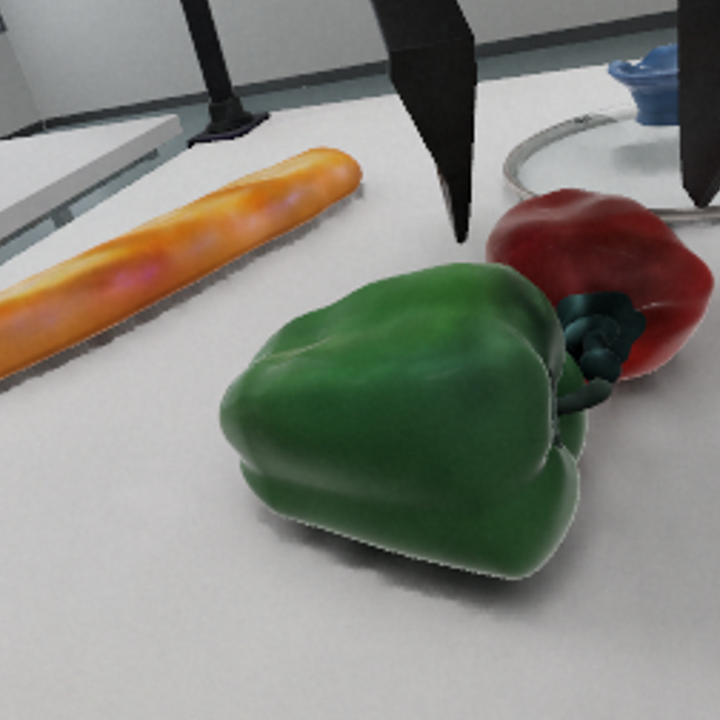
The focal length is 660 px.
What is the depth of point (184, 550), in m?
0.203
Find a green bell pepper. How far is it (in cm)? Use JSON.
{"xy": [361, 415], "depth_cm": 14.5}
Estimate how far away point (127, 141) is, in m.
0.801
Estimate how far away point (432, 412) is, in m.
0.138
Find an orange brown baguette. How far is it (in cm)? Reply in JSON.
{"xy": [130, 267], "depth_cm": 34.4}
